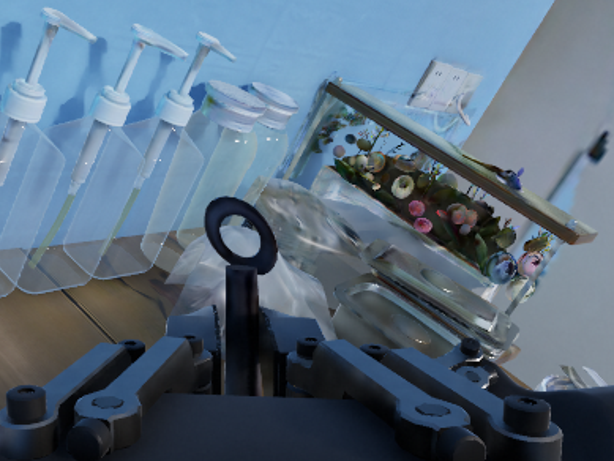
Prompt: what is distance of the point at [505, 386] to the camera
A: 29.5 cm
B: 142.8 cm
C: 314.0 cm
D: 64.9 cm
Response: A

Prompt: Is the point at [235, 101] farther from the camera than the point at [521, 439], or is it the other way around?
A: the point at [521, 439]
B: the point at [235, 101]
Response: B

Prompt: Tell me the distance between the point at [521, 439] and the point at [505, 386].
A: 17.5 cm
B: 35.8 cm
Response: A

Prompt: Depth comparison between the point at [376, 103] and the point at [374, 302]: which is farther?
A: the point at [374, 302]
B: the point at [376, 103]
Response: B

